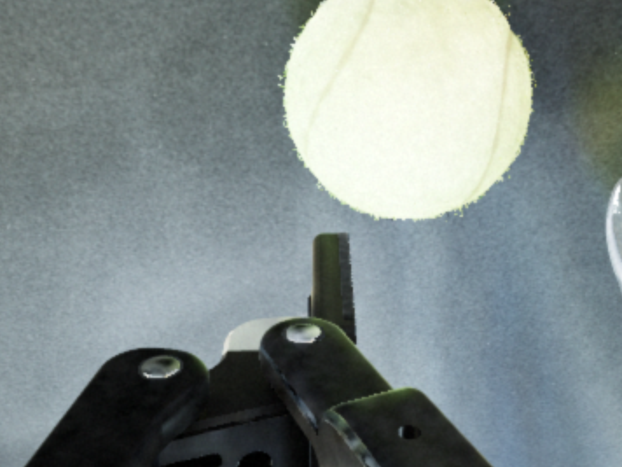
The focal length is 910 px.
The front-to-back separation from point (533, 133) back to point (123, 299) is 5.2 centimeters.
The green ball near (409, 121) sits 22.3 centimeters from the camera.
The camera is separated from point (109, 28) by 28.0 centimeters.
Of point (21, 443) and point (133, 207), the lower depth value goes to point (133, 207).
